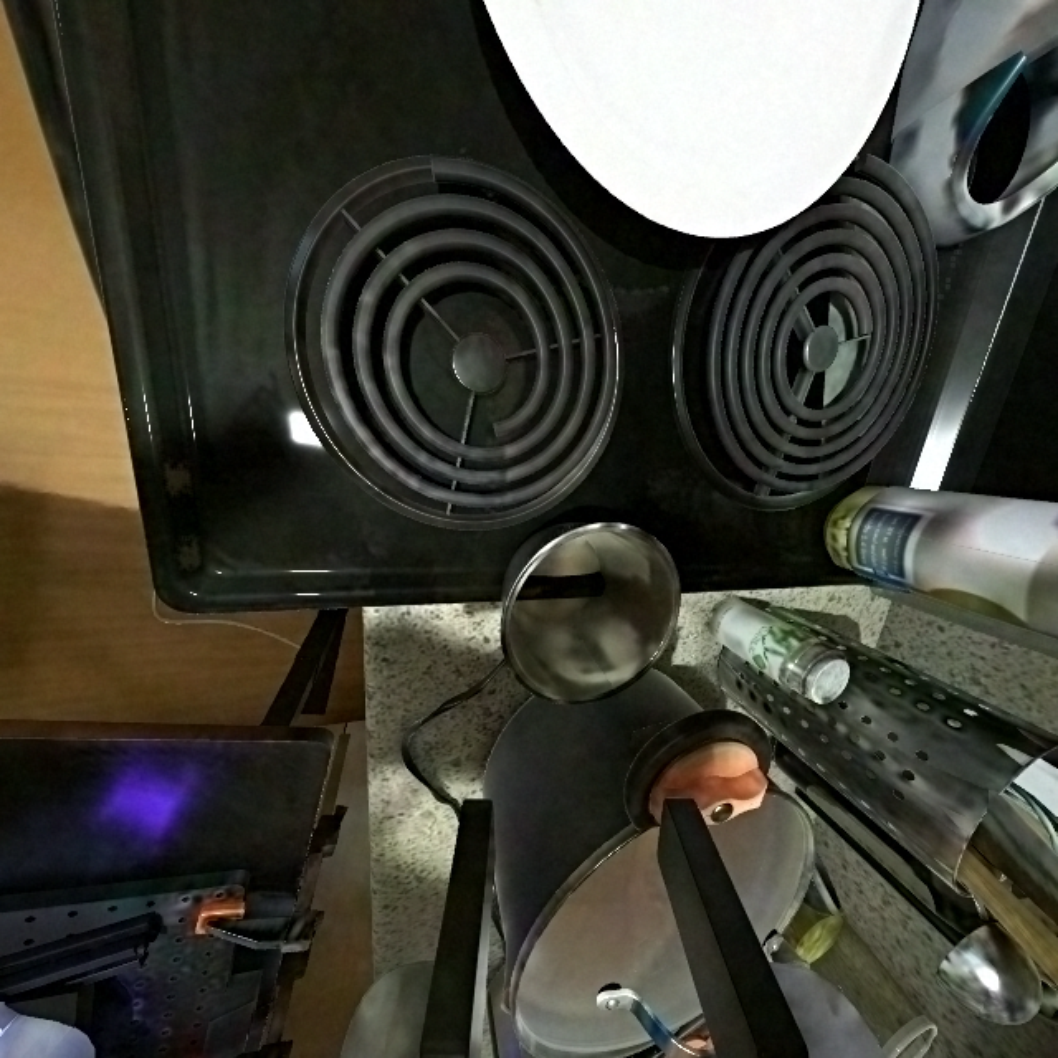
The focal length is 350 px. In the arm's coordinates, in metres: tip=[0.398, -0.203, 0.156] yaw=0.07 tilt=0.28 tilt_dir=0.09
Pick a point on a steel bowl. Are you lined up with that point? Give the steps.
Steel bowl: at (566, 633)
Spot straight below the gripper: (504, 639)
Offset right in the image: about 0.053 m
Offset up in the image: about -0.035 m
Image right, in the arm's axes = (cos(yaw), sin(yaw)) = (cos(0.07), sin(0.07)) = (0.998, 0.070)
Image up, in the arm's axes = (-sin(yaw), cos(yaw)) = (-0.070, 0.998)
Move = offset right * image right + offset up * image up = 0.053 * (0.998, 0.070) + (-0.035) * (-0.070, 0.998) = (0.055, -0.031) m
New position = tip + move = (0.398, -0.203) + (0.055, -0.031) = (0.453, -0.234) m
Length of the move = sqrt(0.055^2 + (-0.031)^2) = 0.063 m
Lined up (within 0.02 m)? 0.063 >= 0.02, so no
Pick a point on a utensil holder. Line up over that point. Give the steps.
Utensil holder: at (934, 835)
Spot straight below the gripper: (504, 639)
Offset right in the image: about 0.256 m
Offset up in the image: about -0.143 m
Image right, in the arm's axes = (cos(yaw), sin(yaw)) = (cos(0.07), sin(0.07)) = (0.998, 0.070)
Image up, in the arm's axes = (-sin(yaw), cos(yaw)) = (-0.070, 0.998)
Move = offset right * image right + offset up * image up = 0.256 * (0.998, 0.070) + (-0.143) * (-0.070, 0.998) = (0.265, -0.125) m
New position = tip + move = (0.398, -0.203) + (0.265, -0.125) = (0.663, -0.328) m
Length of the move = sqrt(0.265^2 + (-0.125)^2) = 0.293 m
Lined up to begin with (within 0.02 m)? 0.293 >= 0.02, so no
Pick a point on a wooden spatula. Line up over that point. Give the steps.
Wooden spatula: at (1029, 855)
Spot straight below the gripper: (504, 639)
Offset right in the image: about 0.248 m
Offset up in the image: about -0.109 m
Image right, in the arm's axes = (cos(yaw), sin(yaw)) = (cos(0.07), sin(0.07)) = (0.998, 0.070)
Image up, in the arm's axes = (-sin(yaw), cos(yaw)) = (-0.070, 0.998)
Move = offset right * image right + offset up * image up = 0.248 * (0.998, 0.070) + (-0.109) * (-0.070, 0.998) = (0.255, -0.091) m
New position = tip + move = (0.398, -0.203) + (0.255, -0.091) = (0.653, -0.294) m
Length of the move = sqrt(0.255^2 + (-0.091)^2) = 0.271 m
Lined up to begin with (within 0.02 m)? 0.271 >= 0.02, so no
